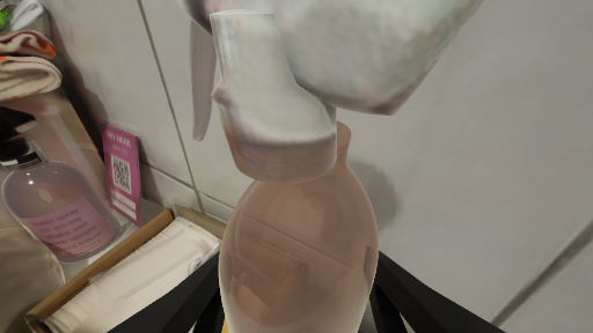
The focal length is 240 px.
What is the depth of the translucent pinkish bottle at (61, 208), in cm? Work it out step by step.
Real size ≈ 14.3 cm
Endpoints: (26, 171), (101, 250)
Size in pixels = sqrt((101 - 26)^2 + (250 - 171)^2) = 109 px
Depth = focal length * real size / size in pixels = 240 * 14.3 / 109 = 31.5 cm
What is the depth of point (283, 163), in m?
0.05
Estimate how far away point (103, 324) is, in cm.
22.1
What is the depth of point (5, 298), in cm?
23.2
